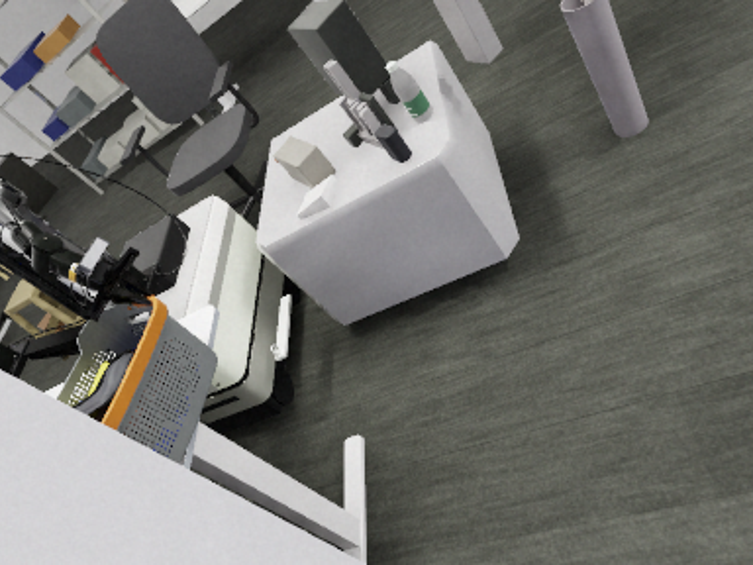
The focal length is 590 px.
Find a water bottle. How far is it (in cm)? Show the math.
Position in the image: (414, 101)
Opposite edges: (389, 63), (426, 119)
Apparent size = sqrt((426 - 389)**2 + (119 - 63)**2) = 67 px
True size ~ 19.4 cm
Depth = focal length * true size / apparent size = 590 * 19.4 / 67 = 170.8 cm
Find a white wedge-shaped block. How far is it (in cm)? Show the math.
Position in the image: (322, 199)
Opposite edges: (297, 215), (339, 185)
Apparent size = sqrt((339 - 297)**2 + (215 - 185)**2) = 52 px
True size ~ 15.6 cm
Depth = focal length * true size / apparent size = 590 * 15.6 / 52 = 177.0 cm
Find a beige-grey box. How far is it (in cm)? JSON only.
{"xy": [304, 159], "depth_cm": 176.0}
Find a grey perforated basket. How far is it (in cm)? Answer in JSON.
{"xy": [159, 330], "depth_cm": 110.5}
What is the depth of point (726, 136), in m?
1.686
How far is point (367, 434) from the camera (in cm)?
184.5
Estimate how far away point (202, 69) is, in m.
2.771
